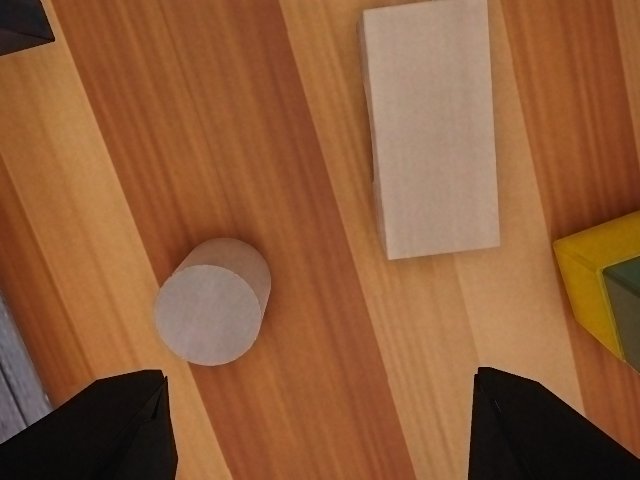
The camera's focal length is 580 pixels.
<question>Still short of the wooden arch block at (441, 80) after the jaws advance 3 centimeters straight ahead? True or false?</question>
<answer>True.</answer>
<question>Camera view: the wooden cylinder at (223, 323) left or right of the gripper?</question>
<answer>Left.</answer>
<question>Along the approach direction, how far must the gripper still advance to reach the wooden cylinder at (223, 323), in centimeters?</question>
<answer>~5.0 centimeters.</answer>
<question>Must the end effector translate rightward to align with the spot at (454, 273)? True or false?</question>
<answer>True.</answer>
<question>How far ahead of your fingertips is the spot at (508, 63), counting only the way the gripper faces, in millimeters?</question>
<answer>~80 millimeters.</answer>
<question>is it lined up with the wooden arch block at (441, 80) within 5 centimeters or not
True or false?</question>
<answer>False.</answer>
